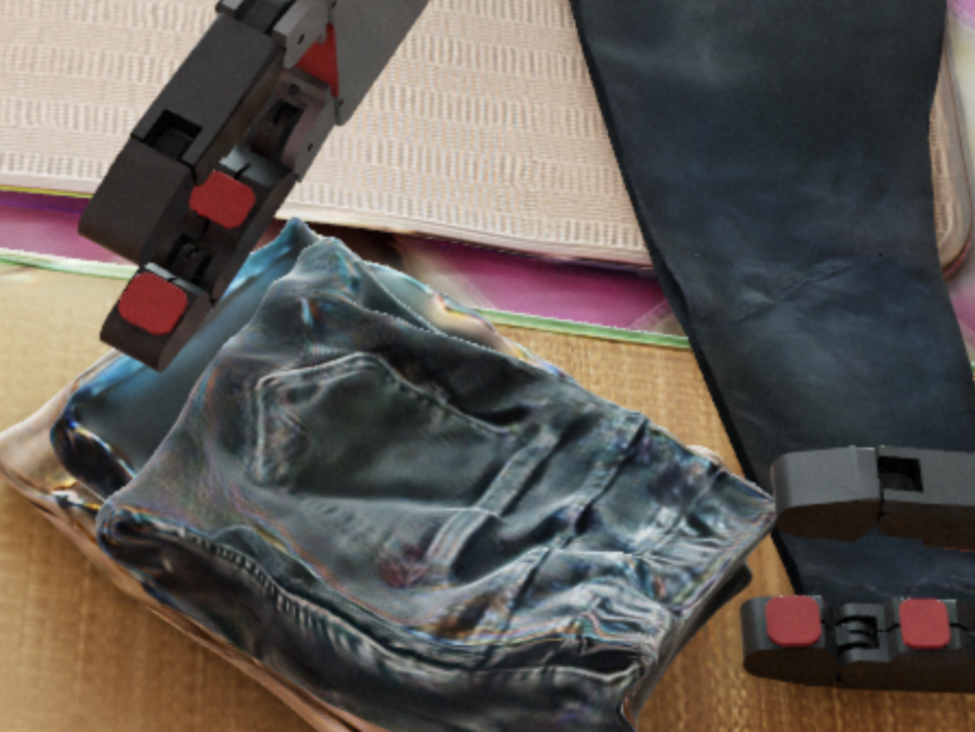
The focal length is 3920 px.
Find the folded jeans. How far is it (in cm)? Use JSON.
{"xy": [441, 581], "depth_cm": 207.8}
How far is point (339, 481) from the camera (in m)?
2.13
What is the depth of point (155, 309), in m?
2.15
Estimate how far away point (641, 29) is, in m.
2.61
